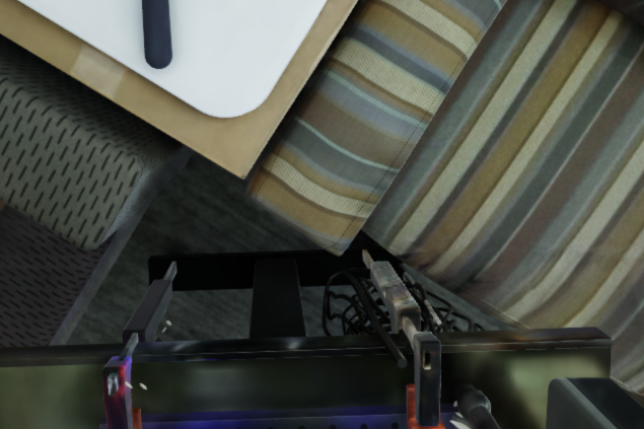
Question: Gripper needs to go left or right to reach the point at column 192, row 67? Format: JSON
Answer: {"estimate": "left"}

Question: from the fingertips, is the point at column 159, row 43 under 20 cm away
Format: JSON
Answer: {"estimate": false}

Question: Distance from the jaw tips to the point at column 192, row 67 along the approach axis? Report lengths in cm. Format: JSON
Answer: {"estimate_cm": 41.7}

